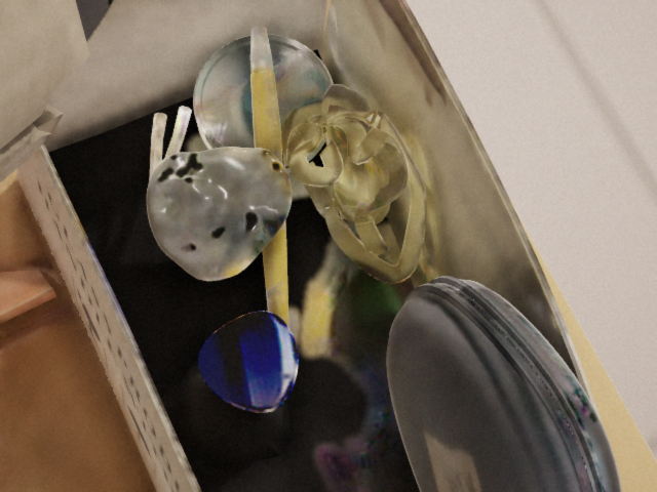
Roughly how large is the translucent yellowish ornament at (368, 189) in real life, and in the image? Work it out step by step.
True size ≈ 5.4 cm
Edges: (308, 101), (418, 262)
Size in pixels = √((418 - 308)² + (262 - 101)²) = 195 px
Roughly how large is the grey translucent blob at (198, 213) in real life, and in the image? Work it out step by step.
True size ≈ 3.7 cm
Edges: (147, 213), (288, 213)
Size in pixels = 288 - 147 = 141 px
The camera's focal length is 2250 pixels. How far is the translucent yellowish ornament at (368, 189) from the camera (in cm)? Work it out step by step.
Depth = focal length × true size / size in pixels = 2250 × 5.4 / 195 = 62.3 cm
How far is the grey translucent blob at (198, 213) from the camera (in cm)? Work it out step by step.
Depth = focal length × true size / size in pixels = 2250 × 3.7 / 141 = 59.0 cm
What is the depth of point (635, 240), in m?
1.426
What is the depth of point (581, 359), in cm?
63.6
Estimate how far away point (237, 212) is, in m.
0.591
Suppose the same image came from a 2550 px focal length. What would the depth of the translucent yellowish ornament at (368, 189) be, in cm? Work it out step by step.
Depth = focal length × true size / size in pixels = 2550 × 5.4 / 195 = 70.6 cm
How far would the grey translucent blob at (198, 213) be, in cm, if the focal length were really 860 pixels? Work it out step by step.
Depth = focal length × true size / size in pixels = 860 × 3.7 / 141 = 22.6 cm
